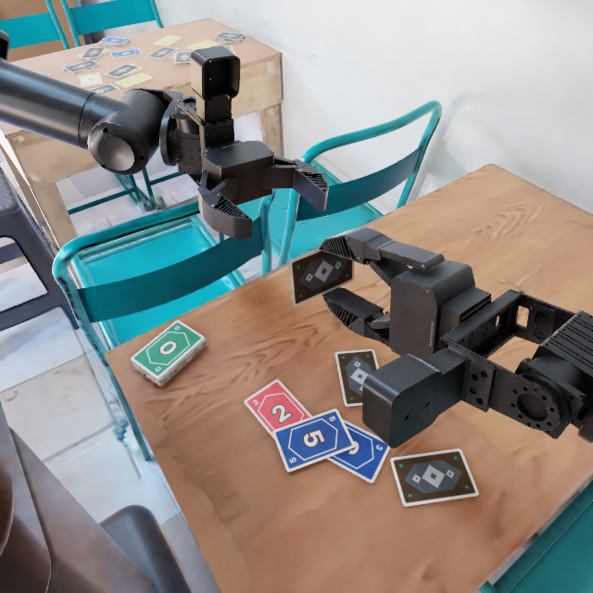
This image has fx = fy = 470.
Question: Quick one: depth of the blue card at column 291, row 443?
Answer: 537 mm

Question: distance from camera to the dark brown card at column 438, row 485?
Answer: 504 mm

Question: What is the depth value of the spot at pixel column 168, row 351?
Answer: 613 mm

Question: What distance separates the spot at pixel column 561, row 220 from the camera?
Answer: 832 mm

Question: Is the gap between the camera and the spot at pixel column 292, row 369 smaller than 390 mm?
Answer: no

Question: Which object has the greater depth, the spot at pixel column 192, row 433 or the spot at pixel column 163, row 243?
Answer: the spot at pixel column 163, row 243

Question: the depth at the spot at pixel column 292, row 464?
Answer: 520 mm

